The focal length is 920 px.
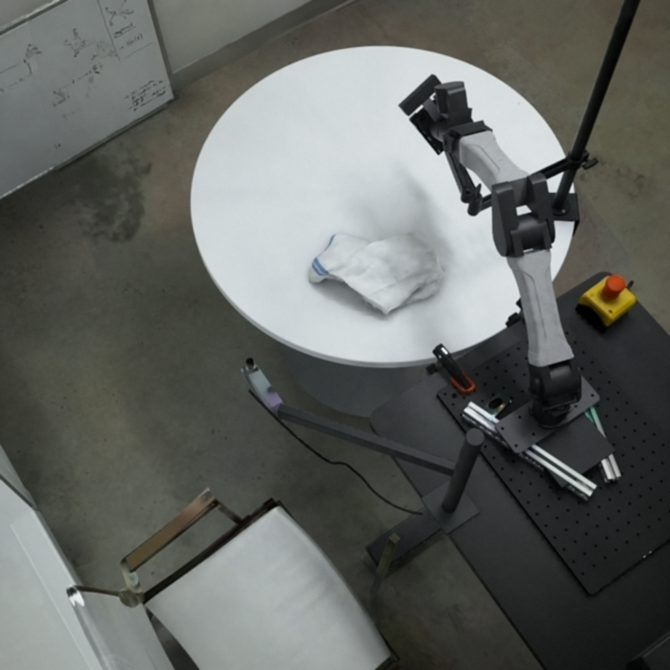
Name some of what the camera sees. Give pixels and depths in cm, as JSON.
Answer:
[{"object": "white cloth", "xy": [393, 271], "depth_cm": 200.6}, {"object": "yellow emergency stop box", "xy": [601, 317], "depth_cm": 179.8}, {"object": "black vertical post", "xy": [626, 22], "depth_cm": 161.1}]

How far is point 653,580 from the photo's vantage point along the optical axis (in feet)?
5.280

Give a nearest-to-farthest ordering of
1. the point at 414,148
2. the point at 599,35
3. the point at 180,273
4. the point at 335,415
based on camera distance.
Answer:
the point at 414,148 < the point at 335,415 < the point at 180,273 < the point at 599,35

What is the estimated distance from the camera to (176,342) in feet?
9.121

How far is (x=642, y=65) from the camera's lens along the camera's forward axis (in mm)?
3255

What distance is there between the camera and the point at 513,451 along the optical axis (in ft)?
5.488

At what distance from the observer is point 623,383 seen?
178.1cm

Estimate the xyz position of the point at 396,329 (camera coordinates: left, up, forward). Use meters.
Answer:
(-0.134, 0.012, 2.000)

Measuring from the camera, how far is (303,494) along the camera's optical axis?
2.557m

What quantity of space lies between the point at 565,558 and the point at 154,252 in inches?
69.31

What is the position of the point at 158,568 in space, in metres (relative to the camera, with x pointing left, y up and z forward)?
(0.472, -0.625, 2.471)

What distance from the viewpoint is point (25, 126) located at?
2.888m

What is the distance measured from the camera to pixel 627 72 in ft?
10.632

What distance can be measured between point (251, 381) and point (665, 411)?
2.603ft

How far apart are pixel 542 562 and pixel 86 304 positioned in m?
1.736

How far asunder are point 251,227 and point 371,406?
2.538 ft

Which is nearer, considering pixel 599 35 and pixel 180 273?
pixel 180 273

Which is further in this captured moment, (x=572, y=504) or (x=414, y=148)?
(x=414, y=148)
